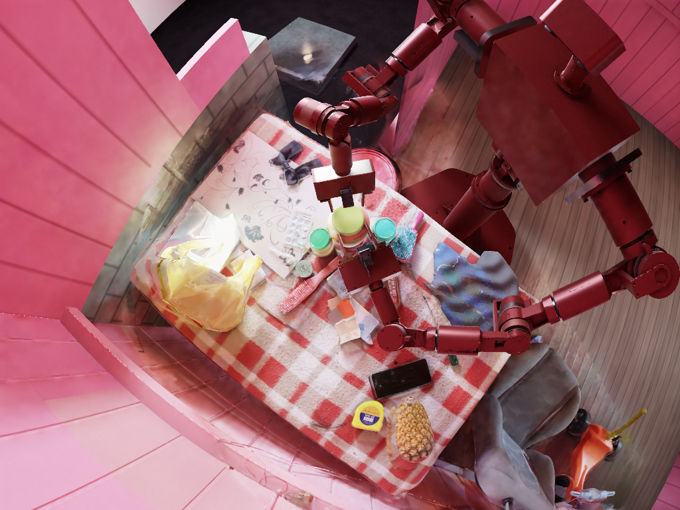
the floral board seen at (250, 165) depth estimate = 1073 millimeters
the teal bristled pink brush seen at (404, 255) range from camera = 954 millimeters
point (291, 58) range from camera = 2007 millimeters
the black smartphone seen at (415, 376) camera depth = 911 millimeters
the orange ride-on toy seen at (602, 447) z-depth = 1318 millimeters
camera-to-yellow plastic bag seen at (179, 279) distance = 907 millimeters
